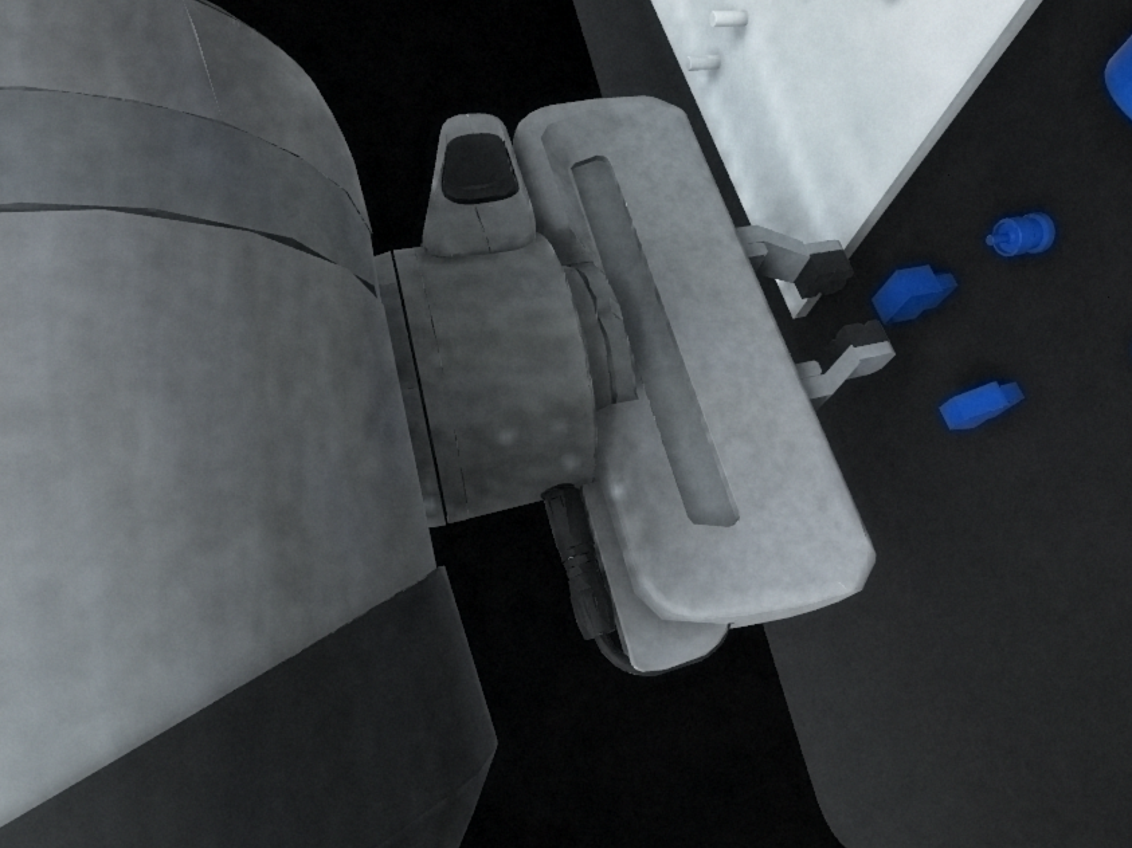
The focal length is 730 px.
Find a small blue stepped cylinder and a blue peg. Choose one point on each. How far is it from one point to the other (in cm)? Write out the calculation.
Small blue stepped cylinder: pixel (1005, 232), depth ≈ 24.5 cm
Blue peg: pixel (1006, 396), depth ≈ 26.7 cm
Offset in the image plane ≈ 5.7 cm
Depth offset = 26.7 - 24.5 = 2.2 cm
Total distance = sqrt(offset in the image plane^2 + depth offset^2) = sqrt(5.7^2 + 2.2^2) = 6.1 cm
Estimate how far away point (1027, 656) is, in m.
0.29
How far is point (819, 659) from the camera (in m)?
0.46
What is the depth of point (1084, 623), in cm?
26.2
